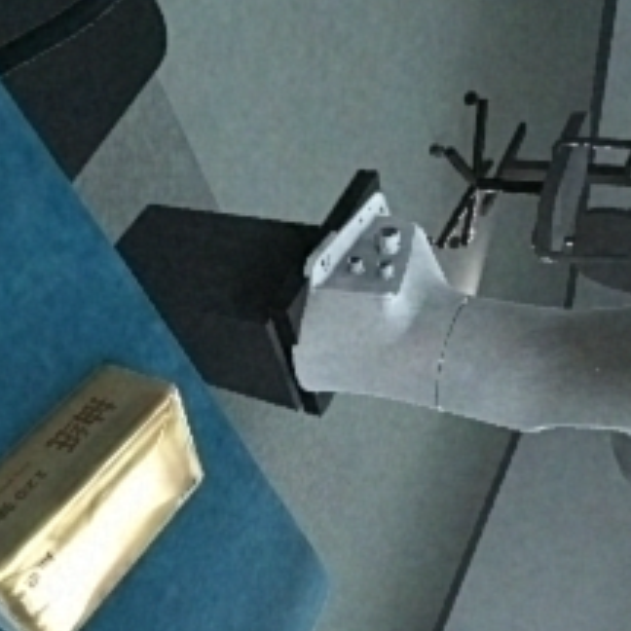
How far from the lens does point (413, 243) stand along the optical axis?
668 millimetres

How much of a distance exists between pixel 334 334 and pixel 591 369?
21.9cm

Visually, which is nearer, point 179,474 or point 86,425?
point 86,425

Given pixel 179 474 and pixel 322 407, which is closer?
pixel 179 474

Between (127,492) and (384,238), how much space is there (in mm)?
381

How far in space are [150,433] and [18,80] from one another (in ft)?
2.229

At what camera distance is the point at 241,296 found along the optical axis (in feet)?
2.121

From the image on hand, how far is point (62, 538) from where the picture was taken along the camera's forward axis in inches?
12.40

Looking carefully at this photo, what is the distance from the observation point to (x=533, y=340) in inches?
21.78

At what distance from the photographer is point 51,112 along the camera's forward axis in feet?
2.995

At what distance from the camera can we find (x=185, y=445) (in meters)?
0.406

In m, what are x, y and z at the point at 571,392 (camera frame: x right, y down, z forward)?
(0.195, 0.069, 0.525)

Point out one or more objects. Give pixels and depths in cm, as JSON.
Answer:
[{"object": "gold tissue pack", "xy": [54, 518], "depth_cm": 31.2}]

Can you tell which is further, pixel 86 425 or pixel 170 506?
pixel 170 506

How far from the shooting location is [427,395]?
1.972 feet

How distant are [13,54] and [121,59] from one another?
64.9 cm

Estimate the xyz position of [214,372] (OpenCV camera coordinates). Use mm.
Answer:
(-120, 74, 730)

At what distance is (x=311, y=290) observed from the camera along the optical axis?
625 mm
